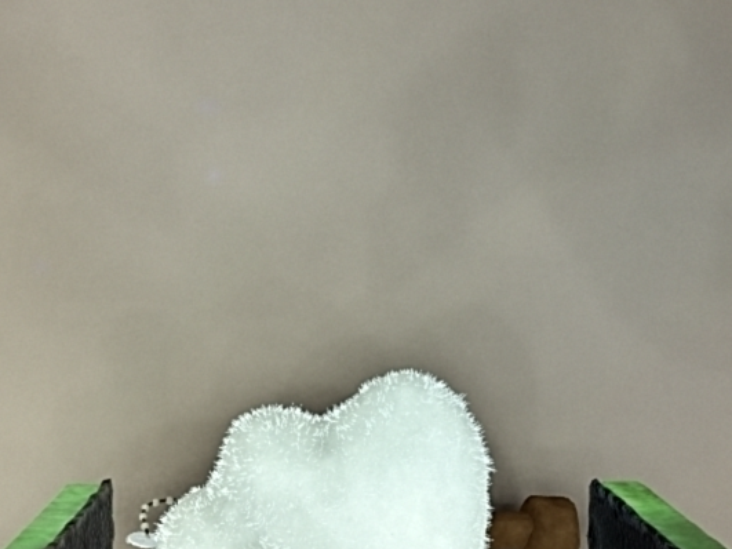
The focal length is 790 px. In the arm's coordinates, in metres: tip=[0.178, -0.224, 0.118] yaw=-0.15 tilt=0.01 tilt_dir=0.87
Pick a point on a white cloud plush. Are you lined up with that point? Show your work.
White cloud plush: pixel (401, 546)
Where the gripper would land: (342, 468)
Offset right in the picture ≈ 0.014 m
Offset up in the picture ≈ -0.017 m
Picture right, in the arm's axes = (cos(yaw), sin(yaw)) = (cos(-0.15), sin(-0.15)) = (0.989, -0.149)
Picture up, in the arm's axes = (-sin(yaw), cos(yaw)) = (0.149, 0.989)
Move = offset right × picture right + offset up × picture up = 0.014 × (0.989, -0.149) + (-0.017) × (0.149, 0.989) = (0.011, -0.019) m
Goal = tip + move = (0.178, -0.224) + (0.011, -0.019) = (0.189, -0.243) m
Length of the move = √(0.011² + (-0.019)²) = 0.022 m
Lined up (within 0.02 m)? 0.022 ≥ 0.02, so no
